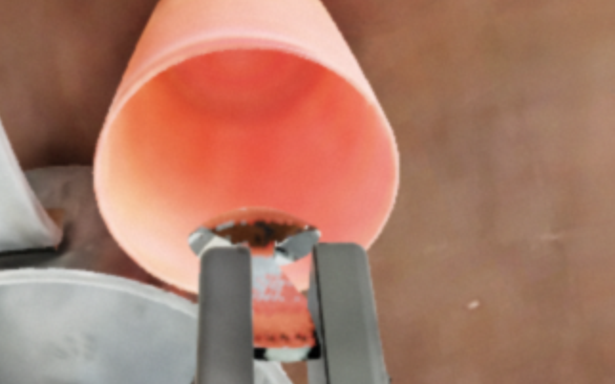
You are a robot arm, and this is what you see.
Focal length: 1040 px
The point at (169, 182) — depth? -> It's about 30.2 cm away.
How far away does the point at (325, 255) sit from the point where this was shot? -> It's roughly 13.5 cm from the lens.
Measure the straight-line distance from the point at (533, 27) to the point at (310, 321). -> About 22.2 cm, straight-line.
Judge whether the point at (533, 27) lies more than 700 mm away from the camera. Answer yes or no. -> no
